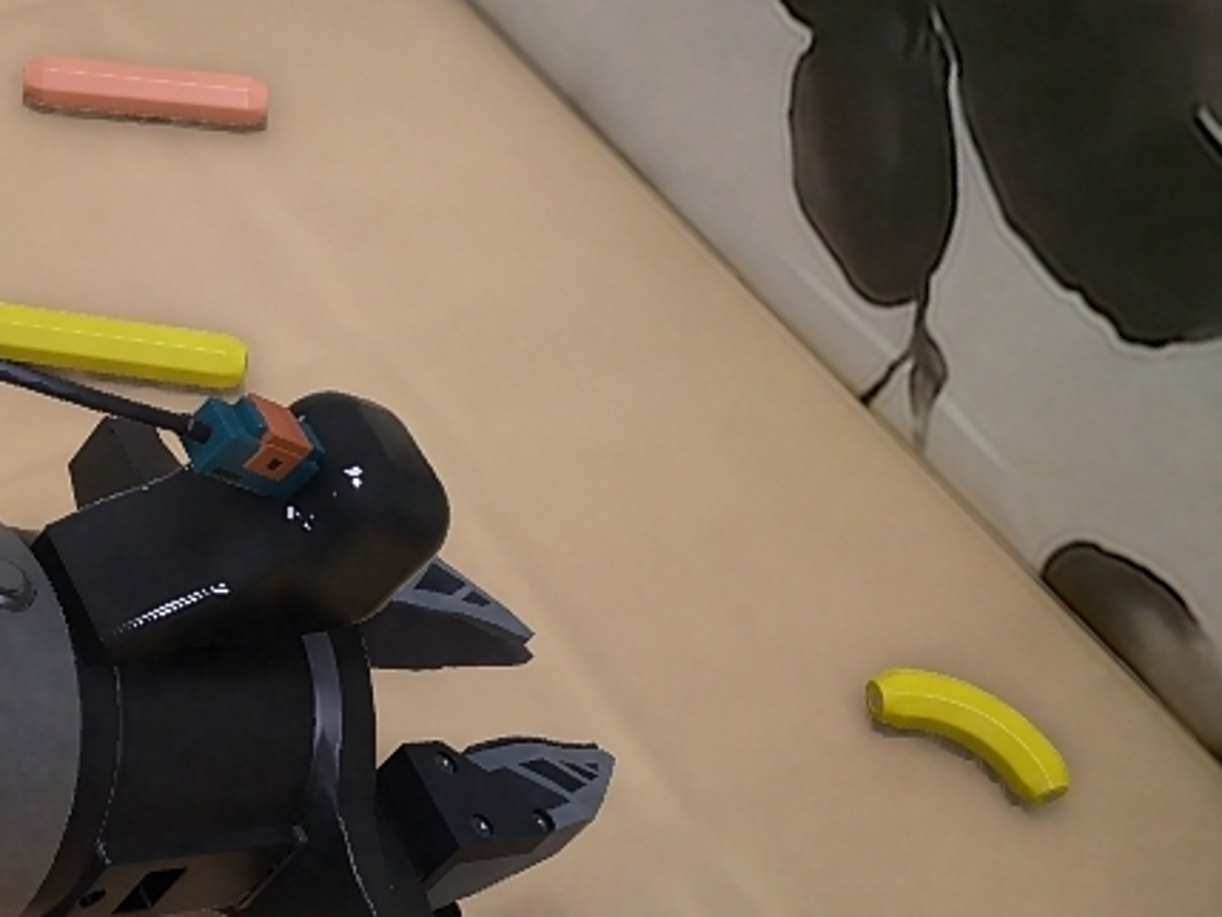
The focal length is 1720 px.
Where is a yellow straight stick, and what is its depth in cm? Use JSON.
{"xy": [152, 351], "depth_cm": 54.8}
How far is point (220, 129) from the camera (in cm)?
63.4
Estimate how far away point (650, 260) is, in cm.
64.0
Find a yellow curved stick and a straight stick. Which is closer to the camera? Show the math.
Yellow curved stick: at (984, 736), depth ≈ 52.9 cm
Straight stick: at (109, 89), depth ≈ 61.5 cm
Comparison: 52.9 < 61.5
Closer: yellow curved stick
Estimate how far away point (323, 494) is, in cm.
28.1
